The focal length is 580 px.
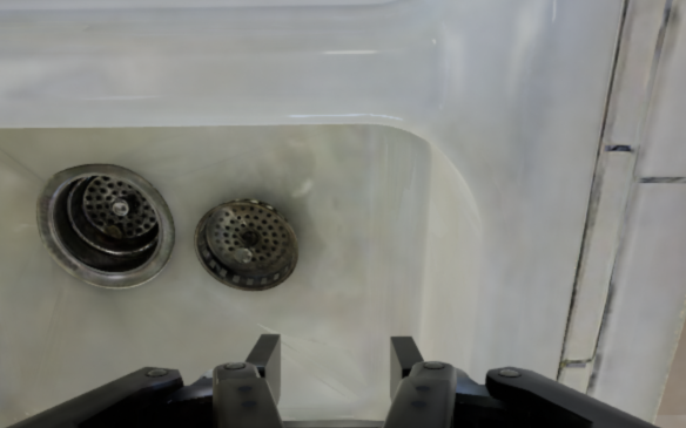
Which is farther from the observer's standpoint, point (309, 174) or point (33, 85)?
point (309, 174)

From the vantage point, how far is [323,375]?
53.8 centimetres

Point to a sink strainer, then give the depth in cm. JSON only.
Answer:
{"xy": [257, 244], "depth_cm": 46.8}

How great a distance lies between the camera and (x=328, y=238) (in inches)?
18.94

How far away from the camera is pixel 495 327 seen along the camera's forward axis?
0.944 ft

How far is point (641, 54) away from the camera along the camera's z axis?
0.752 feet

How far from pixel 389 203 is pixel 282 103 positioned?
8.55 inches

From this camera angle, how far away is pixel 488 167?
258 millimetres

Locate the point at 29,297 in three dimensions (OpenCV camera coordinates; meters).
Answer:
(-0.274, 0.073, 0.504)

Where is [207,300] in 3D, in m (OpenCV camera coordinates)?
(-0.120, 0.077, 0.510)

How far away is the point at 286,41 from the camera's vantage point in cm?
25.0

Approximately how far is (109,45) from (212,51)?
44 millimetres

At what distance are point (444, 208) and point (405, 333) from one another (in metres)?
0.17

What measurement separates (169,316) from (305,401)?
0.15m

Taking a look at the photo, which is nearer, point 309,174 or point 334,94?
point 334,94

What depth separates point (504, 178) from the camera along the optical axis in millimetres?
255

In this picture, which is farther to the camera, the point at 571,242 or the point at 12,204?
the point at 12,204

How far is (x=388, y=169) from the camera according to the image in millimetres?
453
